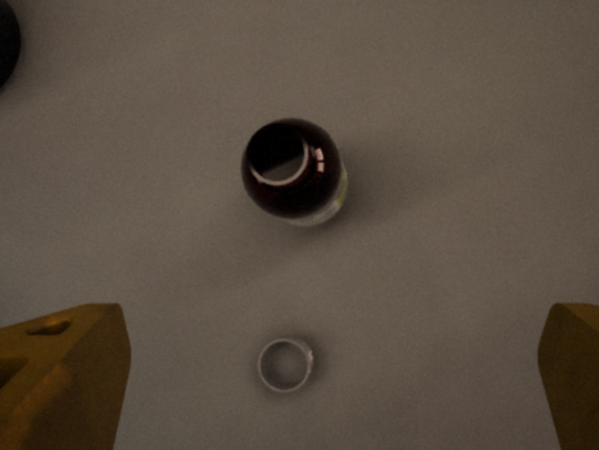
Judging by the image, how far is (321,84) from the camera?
1.180 feet

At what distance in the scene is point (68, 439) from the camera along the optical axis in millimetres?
81

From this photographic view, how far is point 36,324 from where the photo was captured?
0.089 meters

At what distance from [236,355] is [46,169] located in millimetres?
168

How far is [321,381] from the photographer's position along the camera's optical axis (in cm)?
35.0

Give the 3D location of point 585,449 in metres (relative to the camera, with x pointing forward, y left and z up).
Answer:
(0.091, -0.043, -0.034)

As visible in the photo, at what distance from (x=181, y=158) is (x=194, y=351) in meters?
0.118

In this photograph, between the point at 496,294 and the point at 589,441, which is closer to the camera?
the point at 589,441

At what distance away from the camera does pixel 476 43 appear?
1.146 feet

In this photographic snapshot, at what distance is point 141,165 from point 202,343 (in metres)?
0.116

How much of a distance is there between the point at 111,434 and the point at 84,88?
323mm

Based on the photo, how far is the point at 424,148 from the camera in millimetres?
350

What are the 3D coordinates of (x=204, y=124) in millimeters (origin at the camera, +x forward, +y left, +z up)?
(367, 59, 62)

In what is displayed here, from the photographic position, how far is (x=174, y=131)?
0.369 meters

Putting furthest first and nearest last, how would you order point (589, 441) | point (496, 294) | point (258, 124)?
point (258, 124) → point (496, 294) → point (589, 441)

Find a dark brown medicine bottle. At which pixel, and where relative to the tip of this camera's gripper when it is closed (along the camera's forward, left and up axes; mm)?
(305, 191), offset (160, 4, 32)

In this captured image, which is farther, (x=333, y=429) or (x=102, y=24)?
(x=102, y=24)

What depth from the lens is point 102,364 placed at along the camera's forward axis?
9.3 centimetres
